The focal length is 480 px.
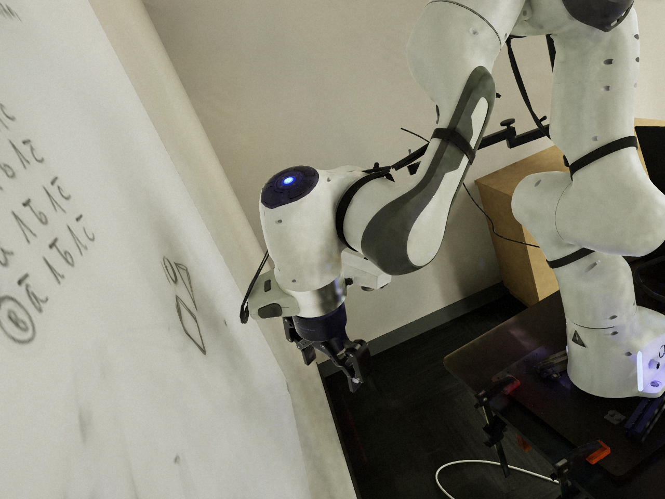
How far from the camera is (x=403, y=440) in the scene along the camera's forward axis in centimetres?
200.5

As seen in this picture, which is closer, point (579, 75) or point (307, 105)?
point (579, 75)

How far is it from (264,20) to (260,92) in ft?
0.916

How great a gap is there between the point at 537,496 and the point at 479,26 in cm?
158.3

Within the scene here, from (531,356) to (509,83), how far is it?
1.630 m

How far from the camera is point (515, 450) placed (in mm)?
1771

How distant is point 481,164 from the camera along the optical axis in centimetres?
234.3

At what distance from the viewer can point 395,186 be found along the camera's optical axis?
557 mm

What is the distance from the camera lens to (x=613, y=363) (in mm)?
809

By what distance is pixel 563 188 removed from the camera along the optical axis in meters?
0.734

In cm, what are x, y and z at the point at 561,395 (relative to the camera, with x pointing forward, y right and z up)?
(90.6, 43.4, -27.6)

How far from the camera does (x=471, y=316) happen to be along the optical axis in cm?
257.0

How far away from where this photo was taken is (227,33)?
193.6 cm

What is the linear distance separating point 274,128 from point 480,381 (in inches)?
57.43

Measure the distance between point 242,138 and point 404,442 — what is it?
1.465m

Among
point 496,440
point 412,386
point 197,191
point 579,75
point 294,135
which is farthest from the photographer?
point 412,386

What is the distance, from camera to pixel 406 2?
6.660ft

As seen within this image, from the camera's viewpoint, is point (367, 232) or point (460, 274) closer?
point (367, 232)

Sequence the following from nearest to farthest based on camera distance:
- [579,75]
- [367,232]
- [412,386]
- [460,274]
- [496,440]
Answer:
[367,232] < [579,75] < [496,440] < [412,386] < [460,274]

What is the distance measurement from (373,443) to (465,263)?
1.029m

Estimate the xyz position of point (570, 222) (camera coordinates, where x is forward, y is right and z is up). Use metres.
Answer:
(0.714, 0.356, 0.040)

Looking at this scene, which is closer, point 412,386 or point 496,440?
point 496,440

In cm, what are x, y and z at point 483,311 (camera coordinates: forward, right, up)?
(257.1, 81.6, -33.2)
